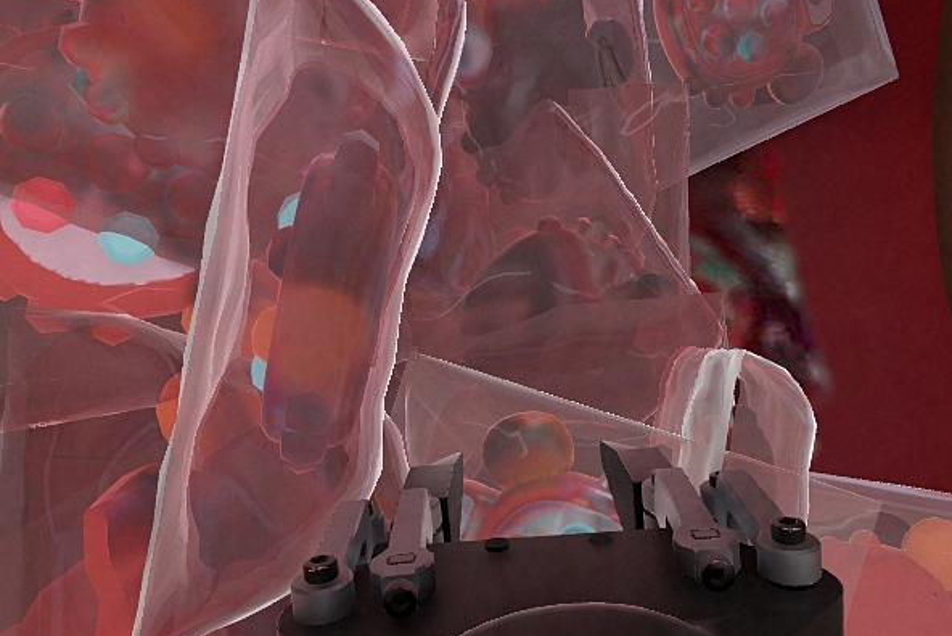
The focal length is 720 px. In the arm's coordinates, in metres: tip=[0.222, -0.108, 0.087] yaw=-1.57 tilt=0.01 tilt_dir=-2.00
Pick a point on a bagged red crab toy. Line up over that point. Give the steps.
Bagged red crab toy: pixel (732, 12)
Spot straight below the gripper: (531, 451)
Error right in the picture ≈ 0.119 m
Error up in the picture ≈ 0.172 m
Picture right, in the arm's axes = (cos(yaw), sin(yaw)) = (cos(-1.57), sin(-1.57)) = (0.001, -1.000)
Picture up, in the arm's axes = (-sin(yaw), cos(yaw)) = (1.000, 0.001)
Move = error right × picture right + error up × picture up = 0.119 × (0.001, -1.000) + 0.172 × (1.000, 0.001) = (0.172, -0.119) m
Goal = tip + move = (0.222, -0.108) + (0.172, -0.119) = (0.394, -0.227) m
Length of the move = √(0.172² + (-0.119)²) = 0.209 m
Lined up to begin with (within 0.02 m)? 0.209 ≥ 0.02, so no
